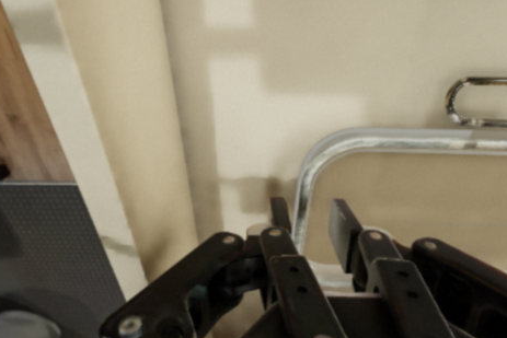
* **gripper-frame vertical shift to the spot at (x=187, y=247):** down: 27 mm
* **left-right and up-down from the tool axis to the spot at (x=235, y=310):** left: 43 mm / down: 122 mm
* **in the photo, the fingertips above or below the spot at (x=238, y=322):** above
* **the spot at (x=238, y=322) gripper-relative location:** left: 41 mm / down: 140 mm / forward: 66 mm
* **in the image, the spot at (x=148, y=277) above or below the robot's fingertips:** below
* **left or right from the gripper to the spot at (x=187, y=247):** left
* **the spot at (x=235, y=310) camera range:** 268 mm
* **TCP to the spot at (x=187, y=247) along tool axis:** 8 mm
